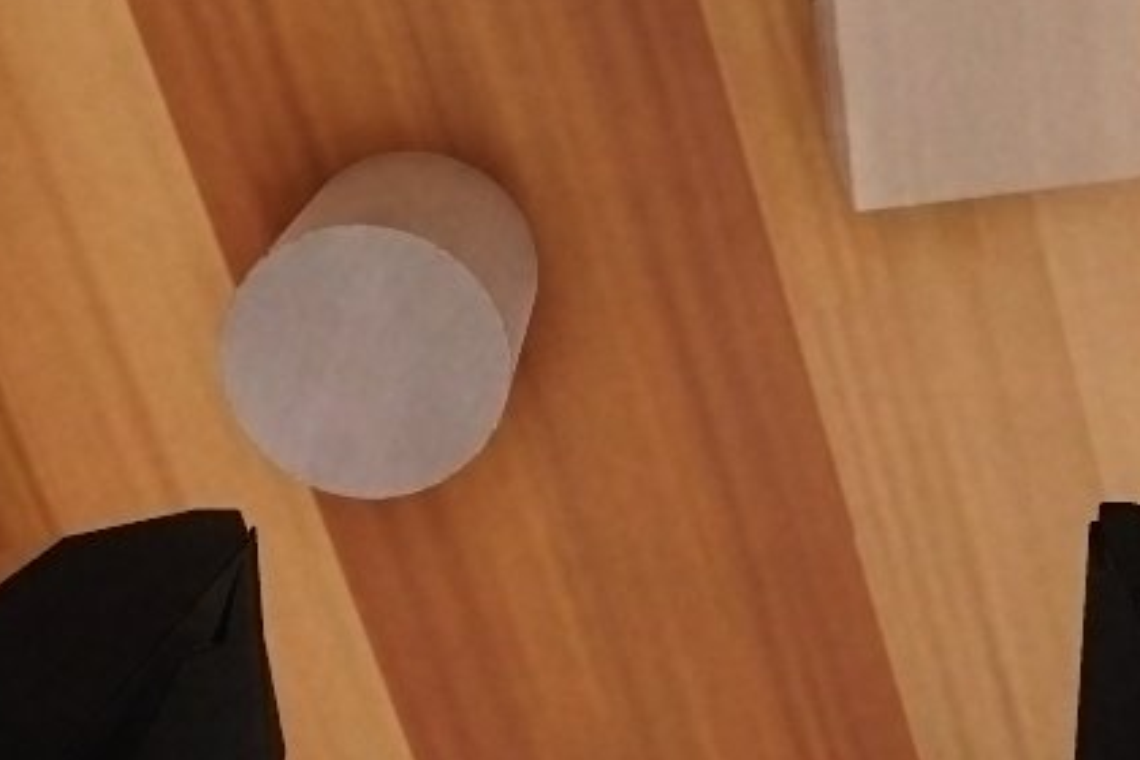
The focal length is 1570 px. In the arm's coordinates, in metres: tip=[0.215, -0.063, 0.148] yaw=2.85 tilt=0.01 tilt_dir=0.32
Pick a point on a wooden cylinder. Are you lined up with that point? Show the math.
Wooden cylinder: pixel (408, 384)
Where the gripper would land: (668, 274)
Error right in the image ≈ -0.024 m
Error up in the image ≈ -0.002 m
Image right, in the arm's axes = (cos(yaw), sin(yaw)) = (cos(2.85), sin(2.85)) = (-0.958, 0.287)
Image up, in the arm's axes = (-sin(yaw), cos(yaw)) = (-0.287, -0.958)
Move = error right × image right + error up × image up = -0.024 × (-0.958, 0.287) + (-0.002) × (-0.287, -0.958) = (0.024, -0.005) m
New position = tip + move = (0.215, -0.063) + (0.024, -0.005) = (0.239, -0.068) m
Distance to move = √(0.024² + (-0.005)²) = 0.025 m
Lined up (within 0.02 m)? 0.025 ≥ 0.02, so no
